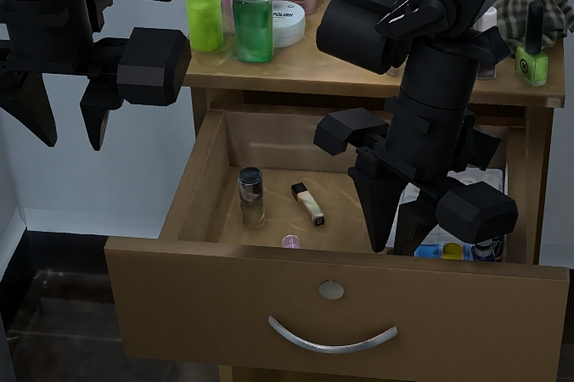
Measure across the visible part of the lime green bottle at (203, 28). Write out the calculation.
Actual size ≈ 3.4 cm
Edge pixels: (188, 30), (222, 26)
Size in pixels = sqrt((222 - 188)^2 + (30 - 26)^2) = 34 px
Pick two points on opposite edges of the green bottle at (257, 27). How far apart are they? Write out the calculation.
Actual size ≈ 3.8 cm
Edge pixels: (234, 27), (273, 27)
Size in pixels = 273 - 234 = 39 px
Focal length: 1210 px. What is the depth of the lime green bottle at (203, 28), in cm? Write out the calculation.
Distance from the camera = focal length * actual size / size in pixels = 1210 * 3.4 / 34 = 121.0 cm
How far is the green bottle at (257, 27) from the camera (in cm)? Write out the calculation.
Distance from the camera = focal length * actual size / size in pixels = 1210 * 3.8 / 39 = 117.9 cm
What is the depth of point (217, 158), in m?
1.203
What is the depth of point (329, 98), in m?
1.377
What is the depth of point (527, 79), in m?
1.142
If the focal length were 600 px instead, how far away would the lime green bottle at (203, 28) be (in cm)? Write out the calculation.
Distance from the camera = focal length * actual size / size in pixels = 600 * 3.4 / 34 = 60.0 cm
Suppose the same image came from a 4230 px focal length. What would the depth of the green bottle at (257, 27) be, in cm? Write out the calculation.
Distance from the camera = focal length * actual size / size in pixels = 4230 * 3.8 / 39 = 412.2 cm
